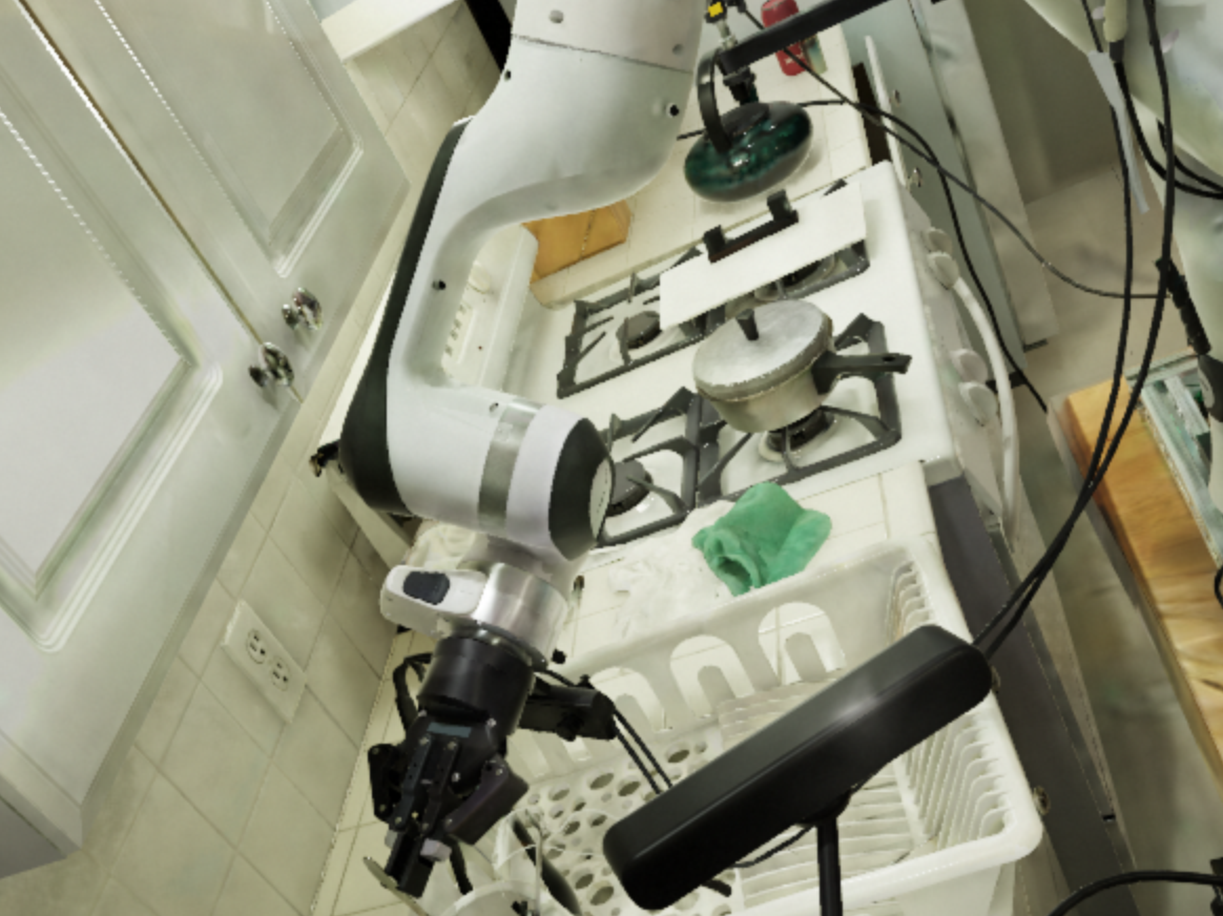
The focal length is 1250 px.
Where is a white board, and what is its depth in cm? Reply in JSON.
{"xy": [717, 269], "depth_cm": 173.2}
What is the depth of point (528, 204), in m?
0.75
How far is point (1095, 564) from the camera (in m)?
2.33
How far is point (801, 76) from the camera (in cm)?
221.1
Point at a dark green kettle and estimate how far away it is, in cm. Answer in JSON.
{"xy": [770, 141], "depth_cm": 185.1}
